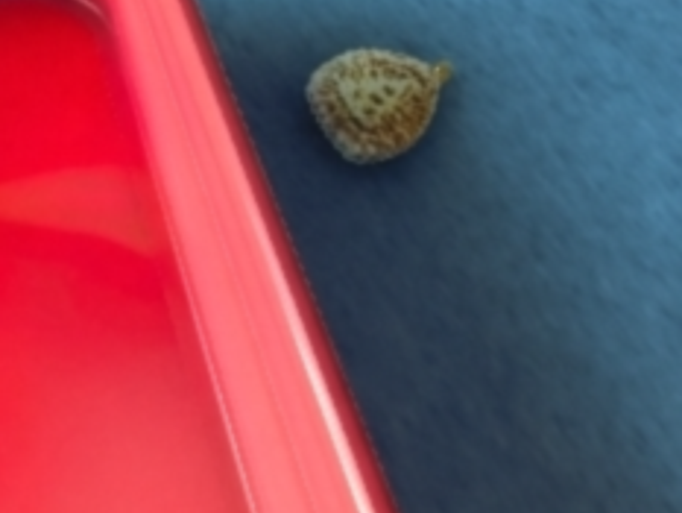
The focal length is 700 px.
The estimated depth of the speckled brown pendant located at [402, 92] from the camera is 126 mm.
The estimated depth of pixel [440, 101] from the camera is 134 mm.
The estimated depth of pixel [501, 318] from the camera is 116 mm.
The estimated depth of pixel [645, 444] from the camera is 109 mm.
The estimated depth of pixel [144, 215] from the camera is 115 mm.
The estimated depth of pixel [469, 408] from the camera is 108 mm.
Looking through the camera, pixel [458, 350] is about 112 mm away.
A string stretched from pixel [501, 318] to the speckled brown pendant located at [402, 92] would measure 44 mm.
